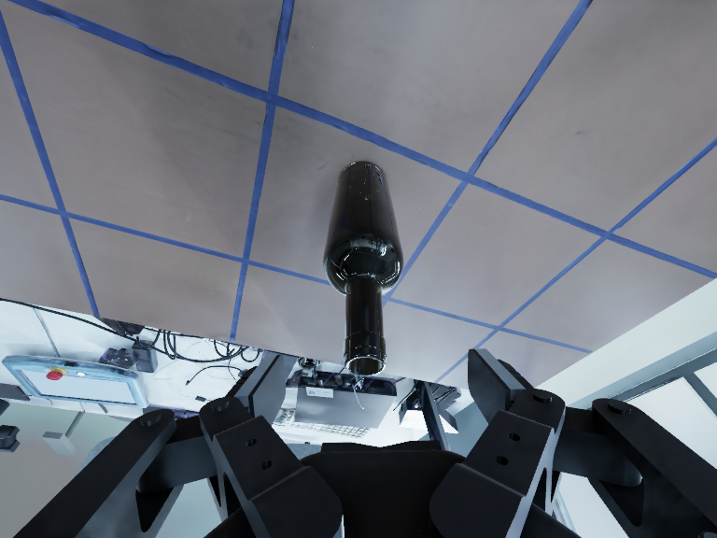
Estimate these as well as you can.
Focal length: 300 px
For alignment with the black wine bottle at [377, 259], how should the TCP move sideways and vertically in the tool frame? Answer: 0.4 centimeters to the right and 4.2 centimeters up
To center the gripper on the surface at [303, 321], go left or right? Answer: Left
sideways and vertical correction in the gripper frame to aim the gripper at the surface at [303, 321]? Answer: 12.3 centimeters to the left and 11.1 centimeters down
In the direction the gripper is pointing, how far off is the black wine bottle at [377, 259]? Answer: 9.7 centimeters
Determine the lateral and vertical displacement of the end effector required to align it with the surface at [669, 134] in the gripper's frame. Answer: 33.5 centimeters to the right and 17.0 centimeters up
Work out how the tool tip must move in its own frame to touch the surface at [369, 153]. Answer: 0.2 centimeters to the left, 15.2 centimeters up and 22.8 centimeters forward
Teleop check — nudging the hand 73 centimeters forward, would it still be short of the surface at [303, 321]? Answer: No
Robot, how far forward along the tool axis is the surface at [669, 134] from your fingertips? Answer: 22.5 centimeters
